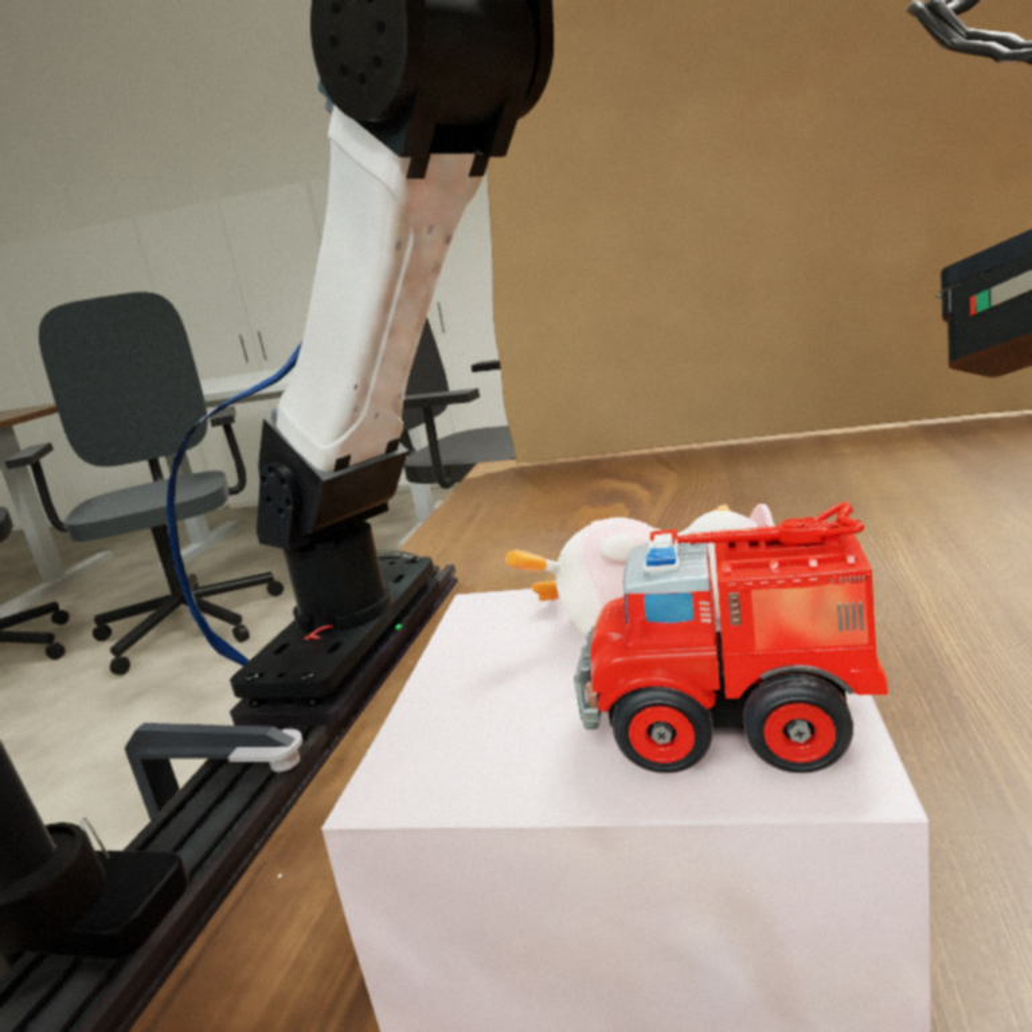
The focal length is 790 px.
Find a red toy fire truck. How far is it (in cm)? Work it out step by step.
Position in the image: (792, 657)
Edge pixels: (575, 675), (874, 630)
Size in pixels = √((874 - 575)² + (675 - 630)²) = 302 px
Physical size ≈ 9.6 cm
Distance = focal length × physical size / size in pixels = 790 × 9.6 / 302 = 25.1 cm
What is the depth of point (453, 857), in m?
0.259
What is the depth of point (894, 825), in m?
0.227
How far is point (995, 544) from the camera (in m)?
0.602
